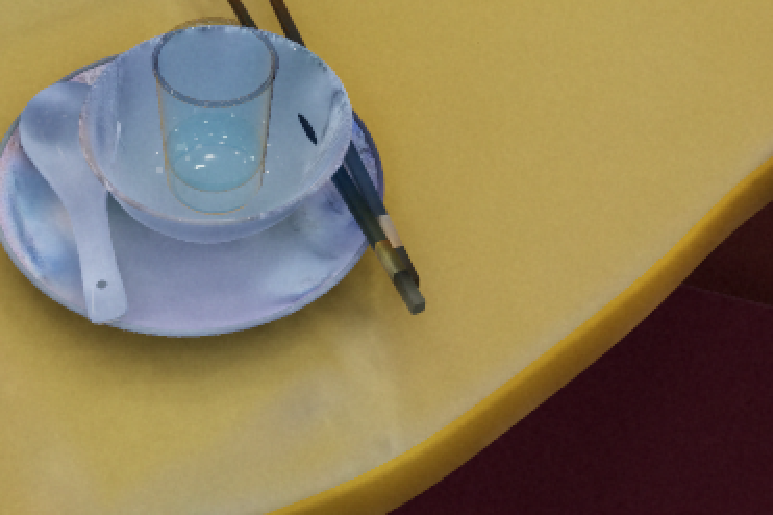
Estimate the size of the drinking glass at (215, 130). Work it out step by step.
Actual size ≈ 8.3 cm
Opposite edges: (215, 17), (215, 214)
Size in pixels = 214 - 17 = 197 px
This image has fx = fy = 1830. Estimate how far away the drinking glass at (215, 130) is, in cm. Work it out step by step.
Distance from the camera = focal length × actual size / size in pixels = 1830 × 8.3 / 197 = 77.1 cm
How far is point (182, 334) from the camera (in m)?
0.720
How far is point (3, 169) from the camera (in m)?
0.775
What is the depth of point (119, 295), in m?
0.724
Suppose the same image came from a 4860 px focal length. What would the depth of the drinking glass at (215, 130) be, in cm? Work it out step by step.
Distance from the camera = focal length × actual size / size in pixels = 4860 × 8.3 / 197 = 204.8 cm
